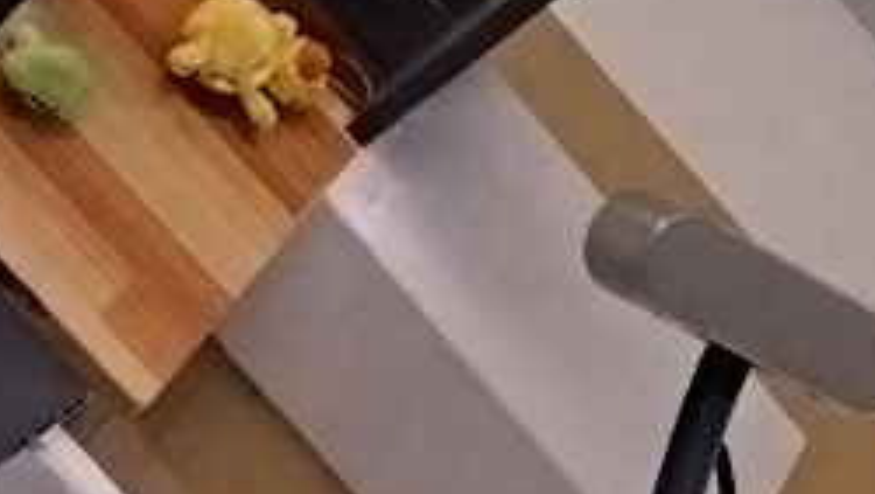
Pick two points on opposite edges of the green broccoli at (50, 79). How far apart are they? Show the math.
Real size: about 3.7 cm
Endpoints: (7, 52), (86, 102)
Size in pixels = sqrt((86 - 7)^2 + (102 - 52)^2) = 93 px
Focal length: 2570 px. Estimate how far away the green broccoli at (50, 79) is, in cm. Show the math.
Distance = focal length * real size / size in pixels = 2570 * 3.7 / 93 = 102.2 cm
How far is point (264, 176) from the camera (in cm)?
105.0
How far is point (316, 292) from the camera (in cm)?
112.7
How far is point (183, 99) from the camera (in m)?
1.039
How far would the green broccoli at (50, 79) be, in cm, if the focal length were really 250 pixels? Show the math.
Distance = focal length * real size / size in pixels = 250 * 3.7 / 93 = 9.9 cm
